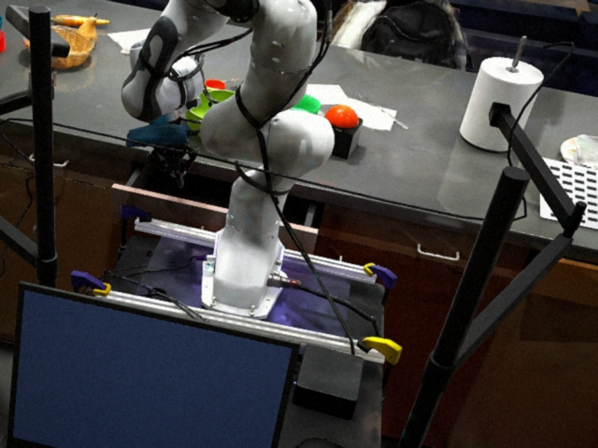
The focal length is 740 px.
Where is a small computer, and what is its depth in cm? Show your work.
Location: (316, 390)
Opposite edges: (319, 412), (337, 351)
Apparent size = sqrt((337 - 319)^2 + (412 - 351)^2) = 64 px
Real size ≈ 12.4 cm
Depth = focal length * real size / apparent size = 740 * 12.4 / 64 = 143.4 cm
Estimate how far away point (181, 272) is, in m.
1.604
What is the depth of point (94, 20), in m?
2.280
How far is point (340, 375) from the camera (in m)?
1.362
